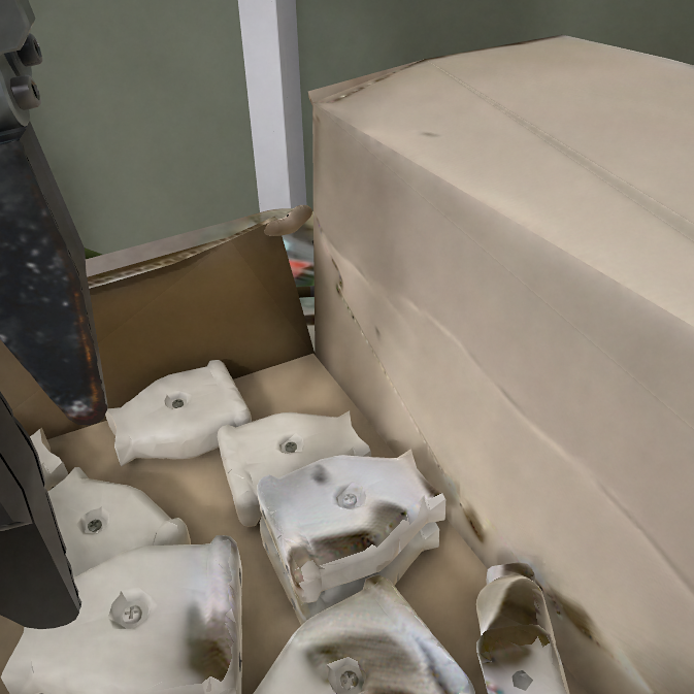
Let me know the depth of the surface at (293, 332).
=> 26.7 centimetres
Give the depth of the stained white plastic bracket at (124, 656) relative to the camera.
=> 13.0 centimetres
Need to know the nearer one: the surface at (189, 293) or the surface at (517, 421).
=> the surface at (517, 421)
I'd like the distance from the camera to the surface at (523, 484).
=> 16.9 centimetres
Need depth of the surface at (683, 155) from the camera.
=> 15.6 centimetres
Which of these two is further from the camera: the surface at (681, 274), the surface at (391, 141)?
=> the surface at (391, 141)
